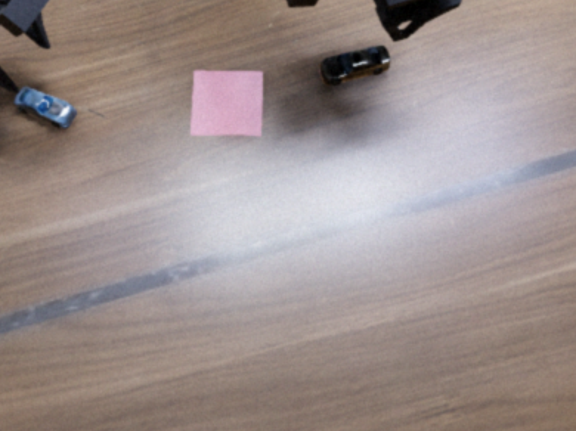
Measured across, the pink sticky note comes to 76 millimeters.
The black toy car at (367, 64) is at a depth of 613 millimeters.
